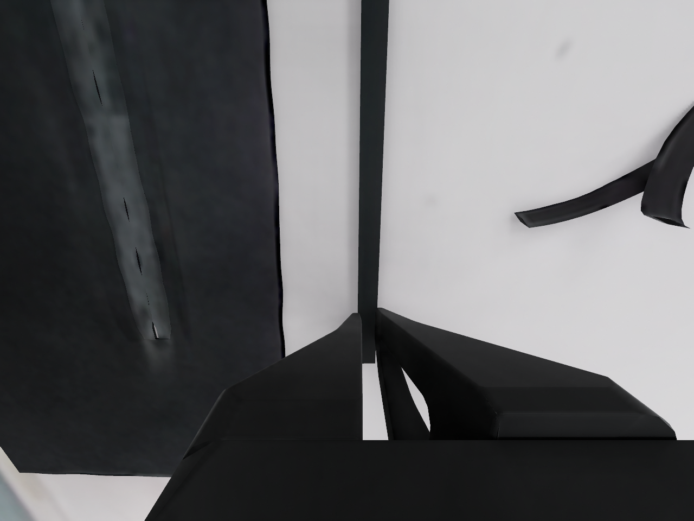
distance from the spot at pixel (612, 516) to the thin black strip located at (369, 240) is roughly 7.9 cm
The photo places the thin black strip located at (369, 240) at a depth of 9.3 cm.
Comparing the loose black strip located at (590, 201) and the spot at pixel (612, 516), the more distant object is the loose black strip located at (590, 201).
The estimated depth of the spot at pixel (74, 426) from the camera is 12.8 cm.
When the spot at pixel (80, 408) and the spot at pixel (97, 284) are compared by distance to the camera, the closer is the spot at pixel (97, 284).
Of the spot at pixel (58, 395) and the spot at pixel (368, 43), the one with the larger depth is the spot at pixel (58, 395).
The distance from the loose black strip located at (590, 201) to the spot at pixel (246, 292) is 13.4 cm.
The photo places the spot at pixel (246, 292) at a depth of 10.3 cm.
